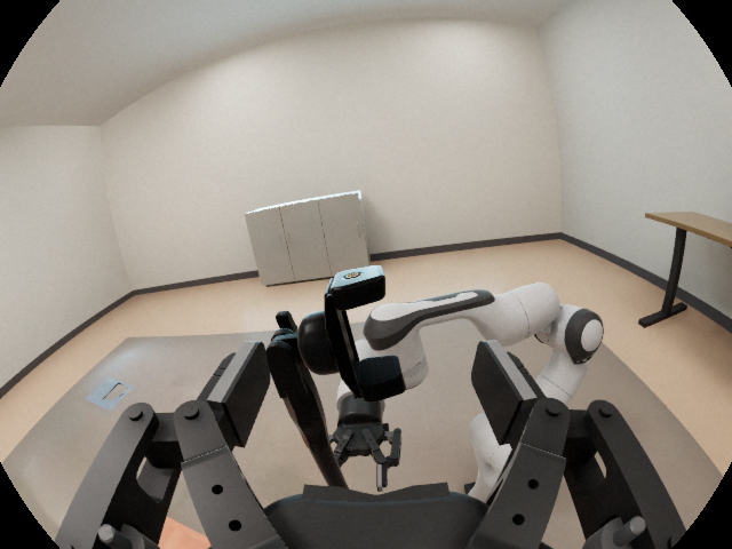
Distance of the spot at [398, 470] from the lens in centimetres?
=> around 86.9 centimeters
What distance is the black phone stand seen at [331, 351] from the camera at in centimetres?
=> around 15.1 centimeters
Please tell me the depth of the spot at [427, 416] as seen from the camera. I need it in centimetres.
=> around 110.5 centimeters
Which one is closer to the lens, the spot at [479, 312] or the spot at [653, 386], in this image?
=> the spot at [479, 312]
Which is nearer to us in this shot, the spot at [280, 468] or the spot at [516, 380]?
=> the spot at [516, 380]
